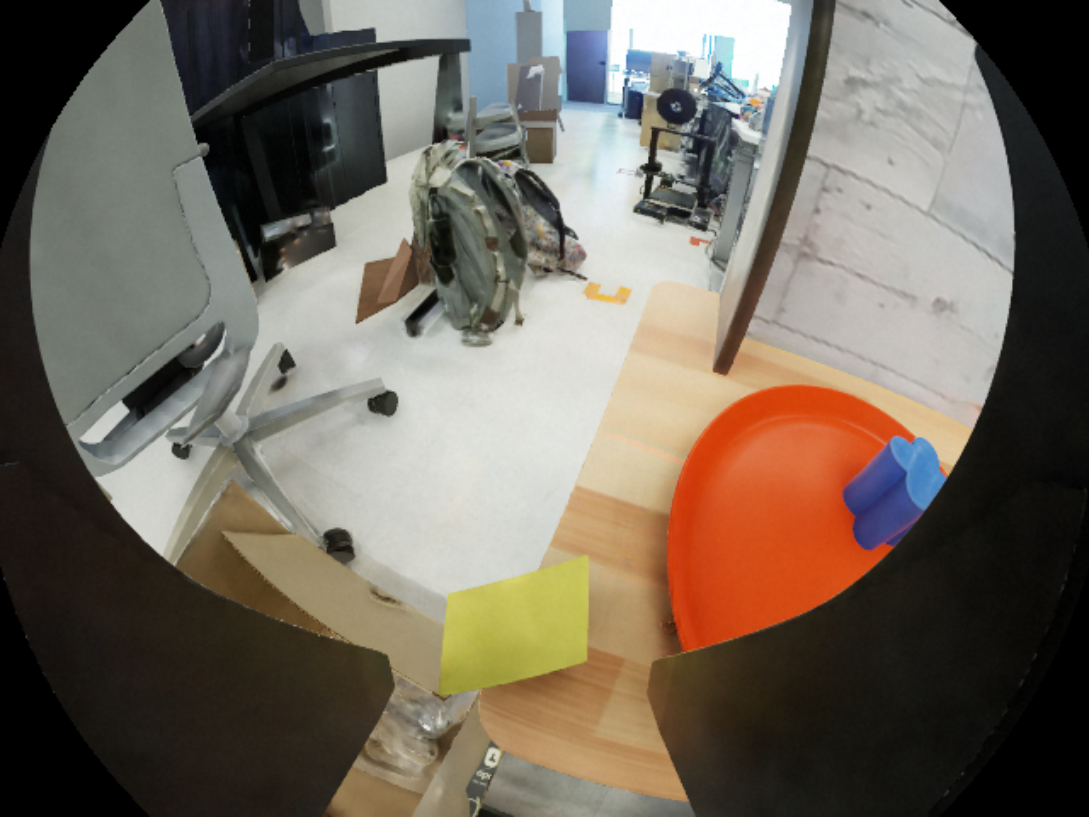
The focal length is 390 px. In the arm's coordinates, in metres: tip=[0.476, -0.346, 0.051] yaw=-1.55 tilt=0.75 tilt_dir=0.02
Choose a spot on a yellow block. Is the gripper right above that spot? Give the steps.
Yellow block: at (526, 639)
Spot straight below the gripper: (525, 682)
Gap right in the image: about 0.002 m
Gap up in the image: about 0.011 m
Image right, in the arm's axes = (cos(yaw), sin(yaw)) = (cos(-1.55), sin(-1.55)) = (0.021, -1.000)
Image up, in the arm's axes = (-sin(yaw), cos(yaw)) = (1.000, 0.021)
Move = gap right * image right + gap up * image up = 0.002 * (0.021, -1.000) + 0.011 * (1.000, 0.021) = (0.011, -0.002) m
Target = tip + move = (0.476, -0.346) + (0.011, -0.002) = (0.487, -0.348) m
Distance to move = sqrt(0.011^2 + (-0.002)^2) = 0.011 m
Lined up (within 0.02 m)? 0.011 < 0.02, so yes
